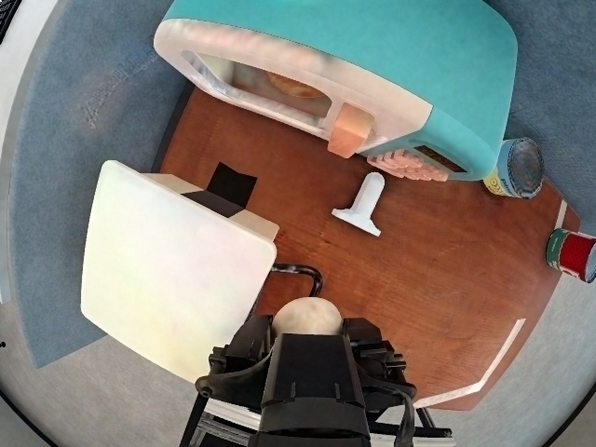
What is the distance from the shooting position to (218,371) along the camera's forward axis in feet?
0.347

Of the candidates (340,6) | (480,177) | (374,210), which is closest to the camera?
(340,6)

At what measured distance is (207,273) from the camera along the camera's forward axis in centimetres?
16.2

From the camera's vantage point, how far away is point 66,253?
0.187 metres

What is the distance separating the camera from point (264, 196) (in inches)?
9.97

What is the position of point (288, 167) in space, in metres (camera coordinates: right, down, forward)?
(-0.009, -0.055, 0.248)

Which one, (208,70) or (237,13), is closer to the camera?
(237,13)

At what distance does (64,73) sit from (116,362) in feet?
5.217

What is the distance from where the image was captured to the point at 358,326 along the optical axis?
130 millimetres

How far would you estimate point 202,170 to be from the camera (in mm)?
250

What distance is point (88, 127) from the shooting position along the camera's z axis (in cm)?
16.8

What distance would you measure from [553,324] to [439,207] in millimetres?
1829

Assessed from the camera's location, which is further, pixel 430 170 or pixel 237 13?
pixel 430 170

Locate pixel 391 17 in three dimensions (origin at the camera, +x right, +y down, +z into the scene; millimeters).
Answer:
(43, -94, 87)

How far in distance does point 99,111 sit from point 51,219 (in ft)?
0.355

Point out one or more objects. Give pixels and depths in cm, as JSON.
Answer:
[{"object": "drawer cabinet", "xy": [162, 306], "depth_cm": 16.8}]

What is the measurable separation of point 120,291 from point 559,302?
6.586 feet

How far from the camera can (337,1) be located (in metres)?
0.086
